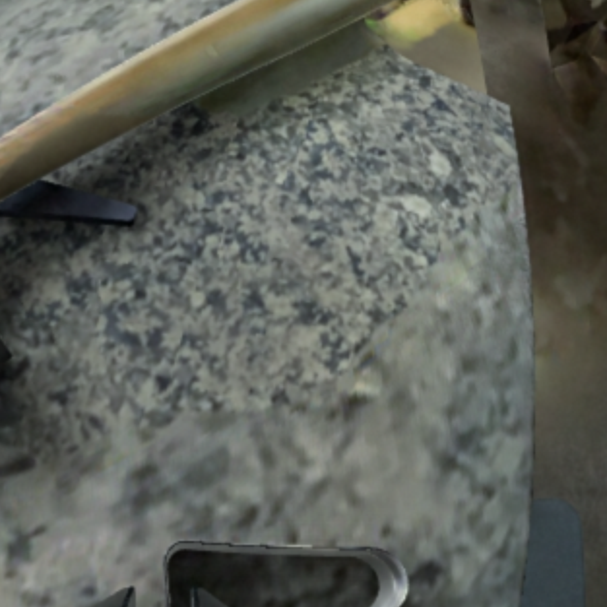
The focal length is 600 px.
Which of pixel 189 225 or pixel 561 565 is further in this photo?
pixel 561 565

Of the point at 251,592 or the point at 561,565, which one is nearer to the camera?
the point at 251,592

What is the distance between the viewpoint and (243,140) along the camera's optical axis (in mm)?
204

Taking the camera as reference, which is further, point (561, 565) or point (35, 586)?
point (561, 565)

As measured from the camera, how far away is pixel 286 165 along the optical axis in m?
0.202

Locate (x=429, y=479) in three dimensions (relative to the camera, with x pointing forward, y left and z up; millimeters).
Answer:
(159, -36, -48)

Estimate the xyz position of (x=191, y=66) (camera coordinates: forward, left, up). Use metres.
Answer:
(0.185, 0.035, 0.078)

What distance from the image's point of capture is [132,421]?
0.151 meters

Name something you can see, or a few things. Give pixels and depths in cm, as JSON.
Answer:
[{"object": "hammer", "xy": [37, 148], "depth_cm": 15.8}, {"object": "bent metal strip", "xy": [388, 563], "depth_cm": 13.3}]

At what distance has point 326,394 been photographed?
166mm

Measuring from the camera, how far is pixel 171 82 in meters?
0.181

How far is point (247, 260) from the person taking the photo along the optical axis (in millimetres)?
181

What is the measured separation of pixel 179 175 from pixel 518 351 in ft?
0.410

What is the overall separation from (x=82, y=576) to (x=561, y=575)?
0.951m

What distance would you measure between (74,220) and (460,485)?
0.459ft

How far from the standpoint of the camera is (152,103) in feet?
0.588

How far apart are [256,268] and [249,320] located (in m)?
0.018

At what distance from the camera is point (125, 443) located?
5.83 inches
